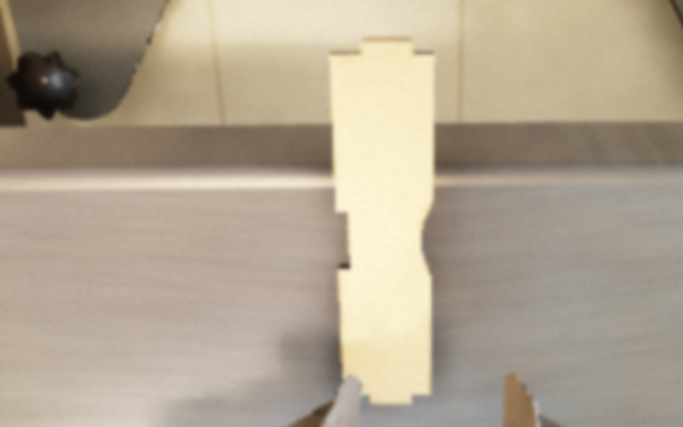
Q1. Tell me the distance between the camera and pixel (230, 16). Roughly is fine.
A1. 0.96 m.

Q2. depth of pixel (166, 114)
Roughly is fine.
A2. 1.00 m.

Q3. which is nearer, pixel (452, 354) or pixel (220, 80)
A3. Pixel (452, 354).

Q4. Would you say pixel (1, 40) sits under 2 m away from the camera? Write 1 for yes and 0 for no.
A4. 1

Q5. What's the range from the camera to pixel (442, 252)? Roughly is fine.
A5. 0.21 m.

